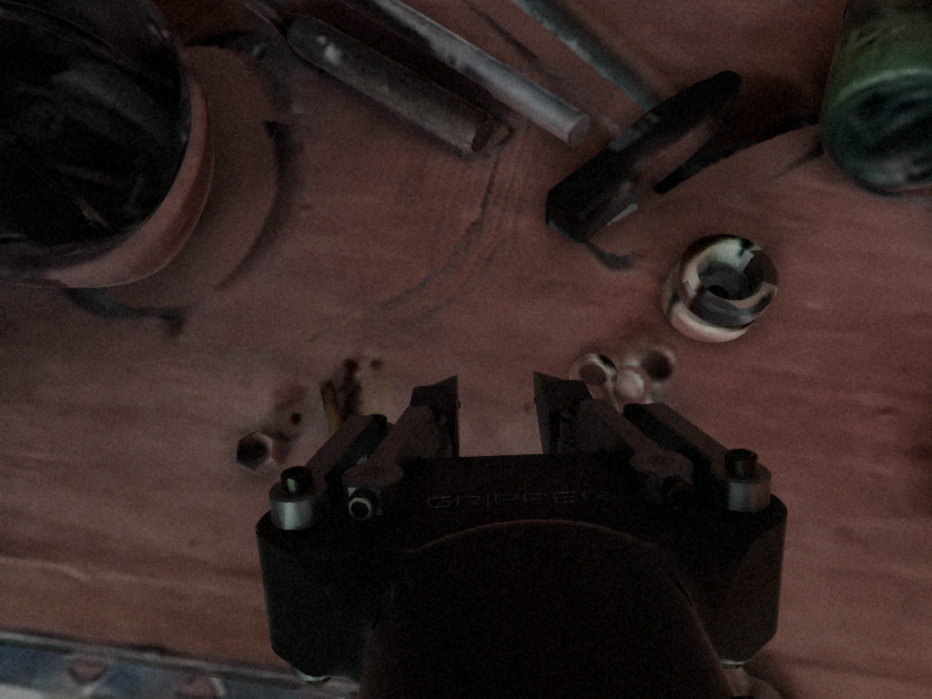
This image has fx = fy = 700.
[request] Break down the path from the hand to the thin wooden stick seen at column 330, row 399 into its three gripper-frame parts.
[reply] left: 6.2 cm, down: 1.7 cm and forward: 2.8 cm
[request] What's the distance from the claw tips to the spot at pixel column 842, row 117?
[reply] 18.8 cm
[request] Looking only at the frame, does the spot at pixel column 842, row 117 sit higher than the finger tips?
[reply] yes
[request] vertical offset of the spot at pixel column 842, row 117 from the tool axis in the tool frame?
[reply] up: 8.9 cm
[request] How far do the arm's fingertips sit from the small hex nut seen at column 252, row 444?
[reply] 9.5 cm
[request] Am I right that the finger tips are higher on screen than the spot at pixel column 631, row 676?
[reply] yes
